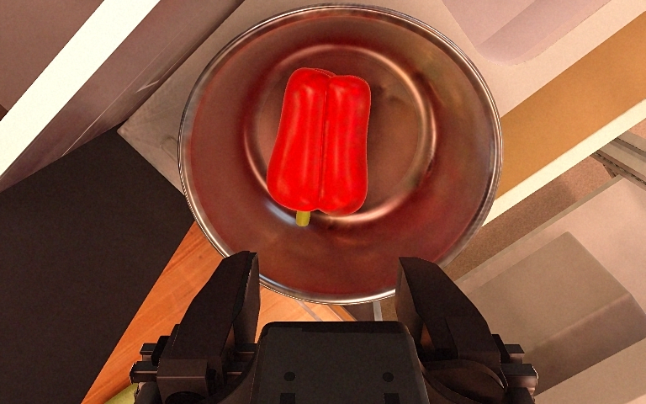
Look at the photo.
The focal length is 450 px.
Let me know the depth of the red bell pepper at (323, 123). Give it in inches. It's 6.7 inches away.
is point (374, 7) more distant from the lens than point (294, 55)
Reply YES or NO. NO
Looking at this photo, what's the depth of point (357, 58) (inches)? Roughly 7.6 inches from the viewpoint.
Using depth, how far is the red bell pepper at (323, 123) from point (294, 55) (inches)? I'd say 1.6 inches.
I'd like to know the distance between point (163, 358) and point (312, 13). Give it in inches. The distance is about 4.3 inches.
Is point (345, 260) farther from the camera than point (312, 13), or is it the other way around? I think point (345, 260).
